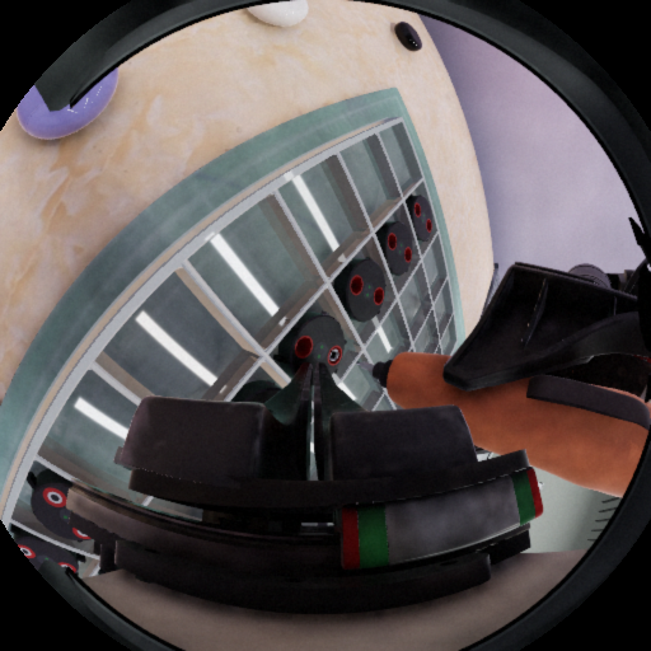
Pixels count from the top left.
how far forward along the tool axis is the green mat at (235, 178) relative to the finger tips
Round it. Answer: about 0.05 m
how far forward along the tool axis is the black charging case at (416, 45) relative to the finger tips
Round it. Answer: about 0.29 m
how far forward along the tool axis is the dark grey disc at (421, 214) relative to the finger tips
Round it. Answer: about 0.14 m
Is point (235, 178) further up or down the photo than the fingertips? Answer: up
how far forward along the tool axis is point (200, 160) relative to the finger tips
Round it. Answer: about 0.04 m
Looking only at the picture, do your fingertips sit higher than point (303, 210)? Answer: no
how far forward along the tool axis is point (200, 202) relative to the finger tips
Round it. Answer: about 0.03 m
